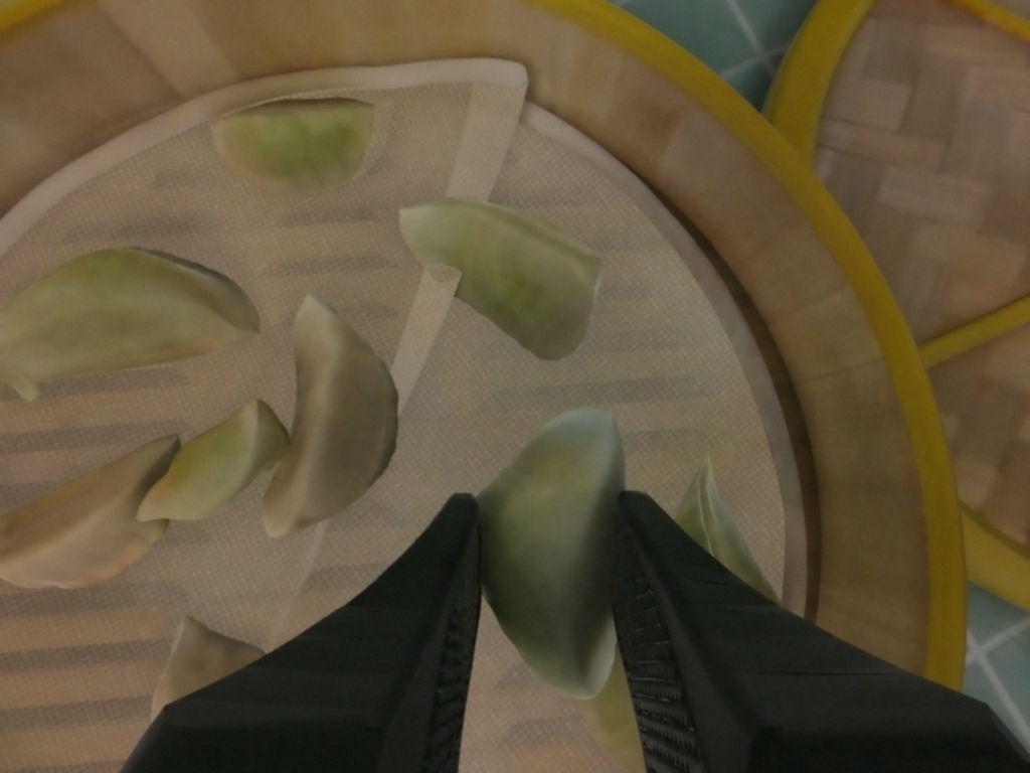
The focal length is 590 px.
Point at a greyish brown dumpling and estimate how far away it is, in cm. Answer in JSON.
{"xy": [305, 483], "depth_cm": 13.0}
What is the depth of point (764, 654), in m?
0.061
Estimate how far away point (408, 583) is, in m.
0.082
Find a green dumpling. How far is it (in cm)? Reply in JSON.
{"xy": [552, 551], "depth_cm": 10.0}
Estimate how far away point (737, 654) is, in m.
0.061
